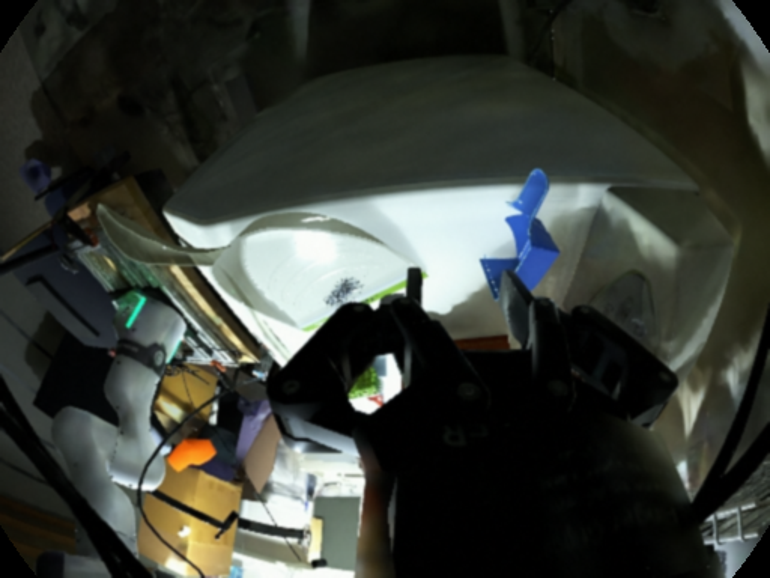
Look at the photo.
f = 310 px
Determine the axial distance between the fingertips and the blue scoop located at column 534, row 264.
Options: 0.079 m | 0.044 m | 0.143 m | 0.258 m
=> 0.079 m
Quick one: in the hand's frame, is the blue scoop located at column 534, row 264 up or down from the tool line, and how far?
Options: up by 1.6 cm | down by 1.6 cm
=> down by 1.6 cm
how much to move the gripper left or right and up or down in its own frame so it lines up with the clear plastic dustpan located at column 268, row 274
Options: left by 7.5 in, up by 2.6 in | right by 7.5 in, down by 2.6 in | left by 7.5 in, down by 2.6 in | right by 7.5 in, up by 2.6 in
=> left by 7.5 in, down by 2.6 in
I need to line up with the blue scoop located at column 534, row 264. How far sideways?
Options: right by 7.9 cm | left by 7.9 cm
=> right by 7.9 cm
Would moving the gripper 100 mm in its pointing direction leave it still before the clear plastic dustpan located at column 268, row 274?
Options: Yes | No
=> Yes
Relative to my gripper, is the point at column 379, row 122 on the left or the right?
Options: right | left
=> left
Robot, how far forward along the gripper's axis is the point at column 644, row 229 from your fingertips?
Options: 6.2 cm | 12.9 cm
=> 6.2 cm
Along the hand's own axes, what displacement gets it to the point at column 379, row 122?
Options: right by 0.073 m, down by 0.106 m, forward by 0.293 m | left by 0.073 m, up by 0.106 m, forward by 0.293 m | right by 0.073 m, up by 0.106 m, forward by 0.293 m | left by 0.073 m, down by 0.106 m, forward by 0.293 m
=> left by 0.073 m, up by 0.106 m, forward by 0.293 m
